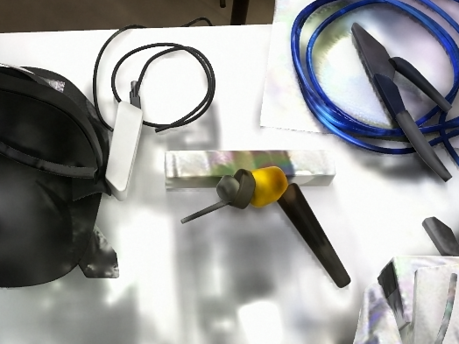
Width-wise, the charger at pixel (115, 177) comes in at 26 mm.
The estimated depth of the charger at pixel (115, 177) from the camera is 775 mm.
